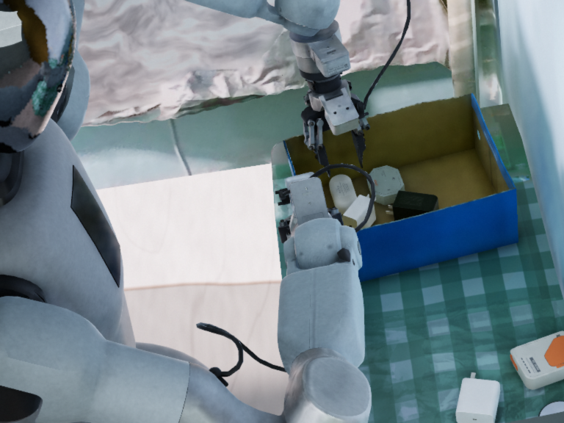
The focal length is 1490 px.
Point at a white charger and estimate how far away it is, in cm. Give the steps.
Location: (474, 400)
Endpoints: (459, 396), (497, 403)
Span in the image = √((497 − 459)² + (403 − 396)²) = 39 px
Physical span ≈ 5.4 cm
Distance from the camera = focal length × physical span / span in the image = 1490 × 5.4 / 39 = 206.3 cm
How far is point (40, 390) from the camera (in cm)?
153.5
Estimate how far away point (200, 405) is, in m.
1.581
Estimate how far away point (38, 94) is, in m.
1.536
